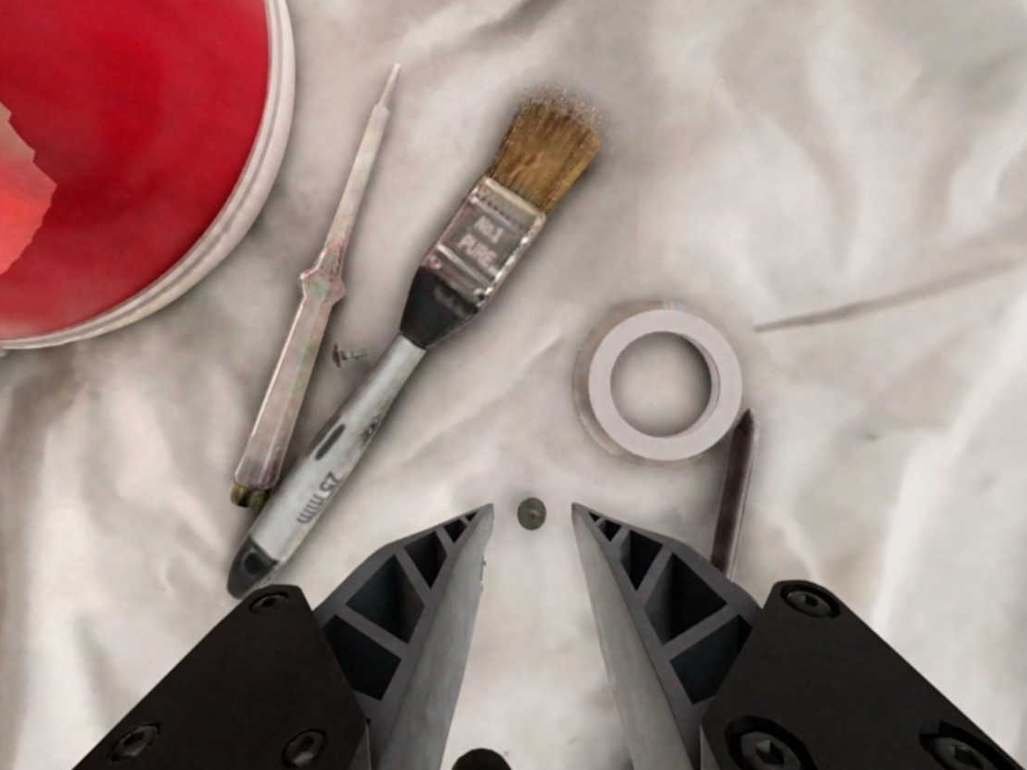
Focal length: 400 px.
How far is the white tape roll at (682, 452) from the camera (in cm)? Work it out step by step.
Real size ≈ 4.7 cm
Opposite edges: (572, 384), (743, 384)
Apparent size = 743 − 572 = 171 px
Depth = focal length × real size ÷ apparent size = 400 × 4.7 ÷ 171 = 11.0 cm
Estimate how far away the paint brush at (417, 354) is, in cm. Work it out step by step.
Real size ≈ 15.6 cm
Opposite edges: (305, 536), (580, 94)
Apparent size = √((580 − 305)² + (536 − 94)²) = 521 px
Depth = focal length × real size ÷ apparent size = 400 × 15.6 ÷ 521 = 12.0 cm
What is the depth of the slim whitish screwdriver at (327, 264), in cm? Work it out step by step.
Real size ≈ 14.3 cm
Opposite edges: (247, 507), (395, 63)
Apparent size = √((395 − 247)² + (507 − 63)²) = 468 px
Depth = focal length × real size ÷ apparent size = 400 × 14.3 ÷ 468 = 12.2 cm
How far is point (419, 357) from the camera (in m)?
0.121
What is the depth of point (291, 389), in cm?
12.0
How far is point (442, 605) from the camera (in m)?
0.061
